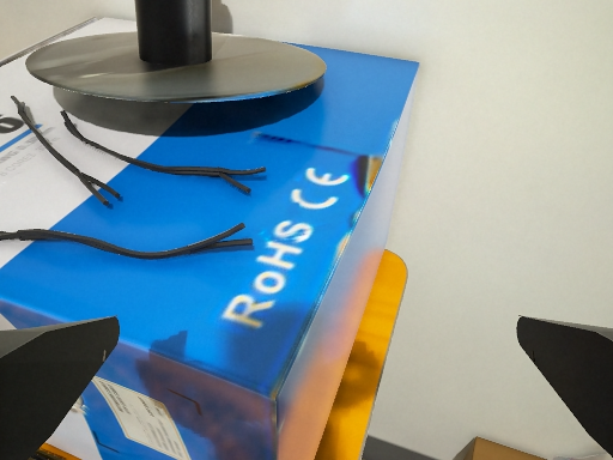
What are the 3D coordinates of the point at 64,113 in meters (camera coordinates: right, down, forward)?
(-0.178, -0.086, 0.343)

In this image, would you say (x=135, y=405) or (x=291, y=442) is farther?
(x=135, y=405)

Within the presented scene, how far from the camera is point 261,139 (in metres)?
0.351

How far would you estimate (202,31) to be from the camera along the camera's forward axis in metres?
0.362

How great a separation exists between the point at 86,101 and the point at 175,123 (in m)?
0.088

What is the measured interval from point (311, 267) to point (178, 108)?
0.689 ft

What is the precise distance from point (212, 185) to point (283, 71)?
0.121 meters

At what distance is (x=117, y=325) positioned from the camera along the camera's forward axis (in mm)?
122

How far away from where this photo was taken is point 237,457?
0.269 metres

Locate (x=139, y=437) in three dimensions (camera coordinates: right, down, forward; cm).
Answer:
(-12.0, 15.0, 33.7)

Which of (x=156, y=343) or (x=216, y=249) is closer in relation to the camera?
(x=156, y=343)

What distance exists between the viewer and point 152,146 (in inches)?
13.51

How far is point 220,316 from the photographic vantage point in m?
0.227

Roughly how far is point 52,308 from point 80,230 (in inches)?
2.29

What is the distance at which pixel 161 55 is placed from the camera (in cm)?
35.9

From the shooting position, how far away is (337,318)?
0.305 meters

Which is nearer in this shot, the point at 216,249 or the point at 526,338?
the point at 526,338

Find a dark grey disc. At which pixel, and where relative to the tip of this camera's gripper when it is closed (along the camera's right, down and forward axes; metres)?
(140, 58), offset (-0.135, -0.162, 0.237)

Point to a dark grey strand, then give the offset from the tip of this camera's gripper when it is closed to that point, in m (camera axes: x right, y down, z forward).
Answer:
(111, 191), offset (-0.123, -0.049, 0.154)
